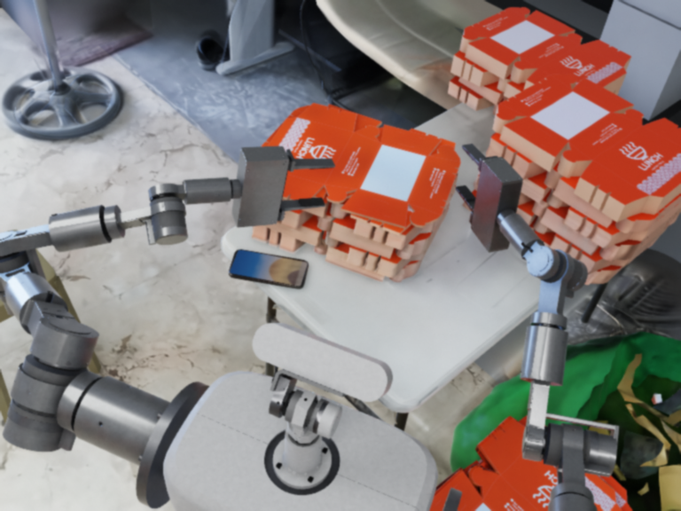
point x=591, y=499 depth estimate	1.13 metres
3D dist point x=630, y=173 to point x=553, y=253	0.42 metres
point x=221, y=192 distance to camera	1.39 metres
point x=630, y=173 camera distance	1.58 metres
Distance (point x=221, y=192, point x=591, y=499)	0.82 metres
point x=553, y=253 camera depth	1.30 metres
